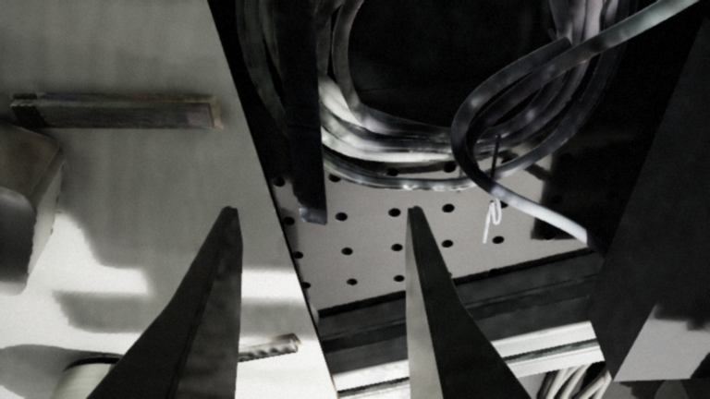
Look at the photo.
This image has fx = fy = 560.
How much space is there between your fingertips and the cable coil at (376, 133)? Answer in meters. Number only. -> 0.099
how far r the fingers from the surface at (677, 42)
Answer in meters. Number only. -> 0.162
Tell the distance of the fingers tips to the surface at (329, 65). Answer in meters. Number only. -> 0.102
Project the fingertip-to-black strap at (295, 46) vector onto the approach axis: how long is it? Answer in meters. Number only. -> 0.074
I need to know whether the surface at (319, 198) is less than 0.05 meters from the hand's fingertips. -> Nope.
